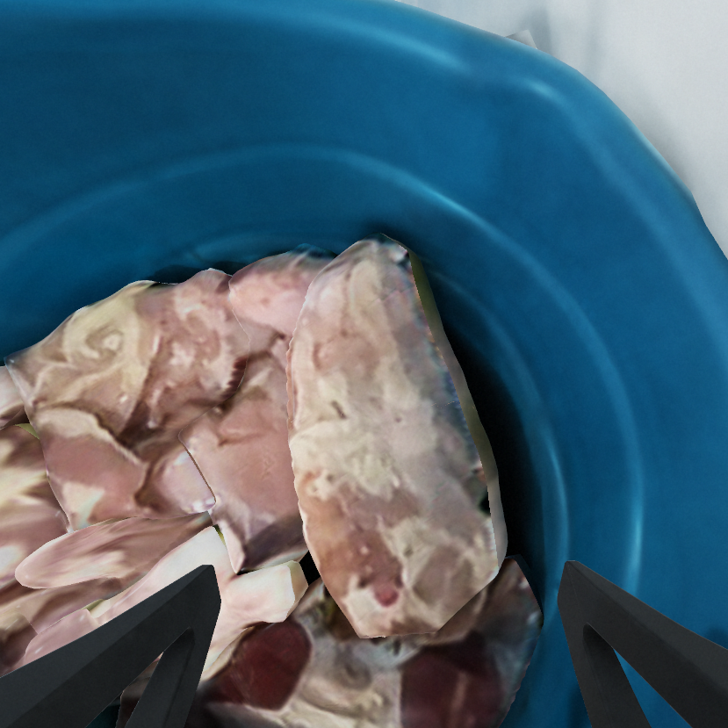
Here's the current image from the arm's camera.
* **distance, fingertips to the raw meat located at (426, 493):** 10.0 centimetres
* **required end effector move to reach the raw chicken located at (156, 345):** Left: 12.6 centimetres; up: 2.8 centimetres; forward: 14.3 centimetres
* **pixel (547, 669) from gripper fingertips:** 14.6 centimetres
